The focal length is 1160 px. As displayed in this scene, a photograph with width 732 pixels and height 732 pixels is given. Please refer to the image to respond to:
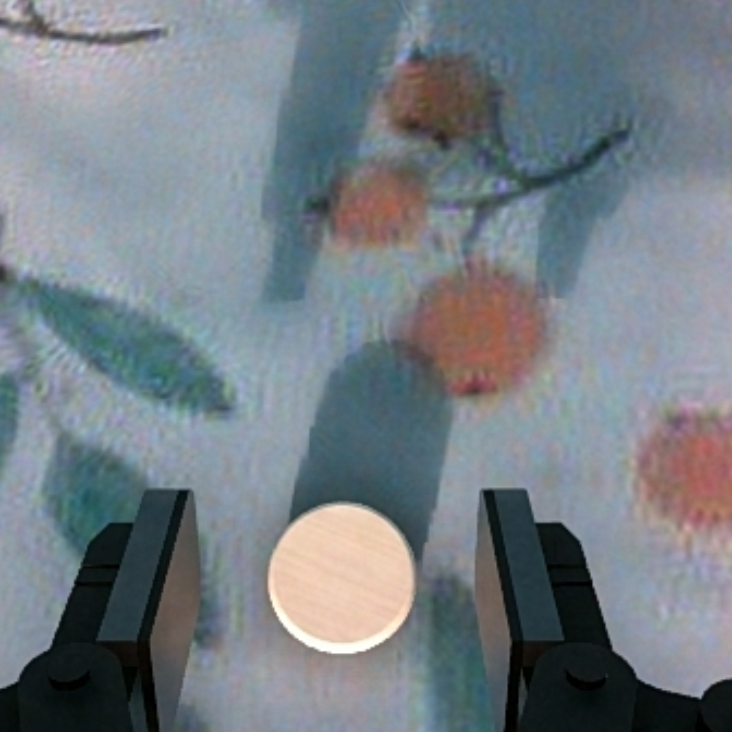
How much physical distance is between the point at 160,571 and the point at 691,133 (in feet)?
0.457

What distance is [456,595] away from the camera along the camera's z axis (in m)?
0.202

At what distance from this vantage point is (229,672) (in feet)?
0.648

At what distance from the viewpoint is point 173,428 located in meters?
0.210

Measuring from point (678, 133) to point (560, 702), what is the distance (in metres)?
0.135

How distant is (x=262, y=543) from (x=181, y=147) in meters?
0.080

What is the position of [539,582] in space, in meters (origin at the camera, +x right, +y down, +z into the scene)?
(0.023, 0.029, 0.153)

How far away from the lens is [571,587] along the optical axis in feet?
0.520

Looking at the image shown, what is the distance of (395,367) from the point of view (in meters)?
0.215

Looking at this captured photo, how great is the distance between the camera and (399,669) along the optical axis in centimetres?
19.8

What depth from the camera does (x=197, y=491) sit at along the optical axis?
8.14 inches

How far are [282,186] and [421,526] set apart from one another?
0.234 ft

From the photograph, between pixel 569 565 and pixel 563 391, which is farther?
pixel 563 391

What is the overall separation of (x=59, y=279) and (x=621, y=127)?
113 mm

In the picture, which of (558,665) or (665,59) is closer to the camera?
(558,665)

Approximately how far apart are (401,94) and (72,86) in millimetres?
65

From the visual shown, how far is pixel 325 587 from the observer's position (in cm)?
19.1

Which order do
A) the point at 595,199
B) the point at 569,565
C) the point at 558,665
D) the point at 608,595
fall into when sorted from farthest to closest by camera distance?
the point at 595,199, the point at 608,595, the point at 569,565, the point at 558,665

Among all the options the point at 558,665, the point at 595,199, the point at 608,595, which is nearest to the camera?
the point at 558,665

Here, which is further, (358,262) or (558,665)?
(358,262)

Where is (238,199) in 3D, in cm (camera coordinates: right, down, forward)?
(-2.5, -3.2, 22.5)

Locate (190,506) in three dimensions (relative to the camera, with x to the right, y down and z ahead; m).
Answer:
(-0.026, 0.021, 0.174)

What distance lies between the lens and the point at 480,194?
0.226 m
